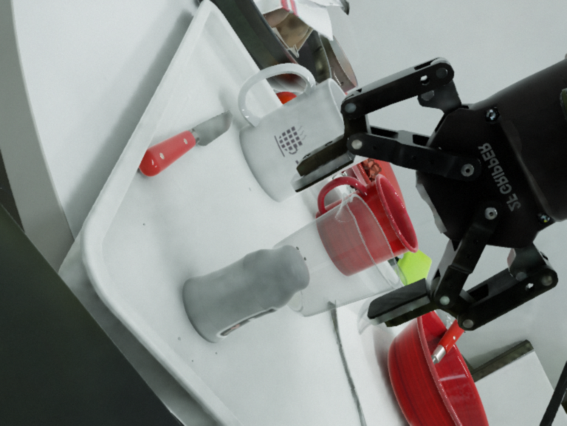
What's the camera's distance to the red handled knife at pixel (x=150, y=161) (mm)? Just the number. 418
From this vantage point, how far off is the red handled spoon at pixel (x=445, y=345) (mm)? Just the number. 732
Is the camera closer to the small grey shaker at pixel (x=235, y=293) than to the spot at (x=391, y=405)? Yes
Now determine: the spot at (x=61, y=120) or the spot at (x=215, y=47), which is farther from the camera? spot at (x=215, y=47)
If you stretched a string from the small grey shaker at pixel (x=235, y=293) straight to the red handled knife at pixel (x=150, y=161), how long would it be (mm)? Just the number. 101
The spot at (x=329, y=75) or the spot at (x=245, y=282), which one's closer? spot at (x=245, y=282)
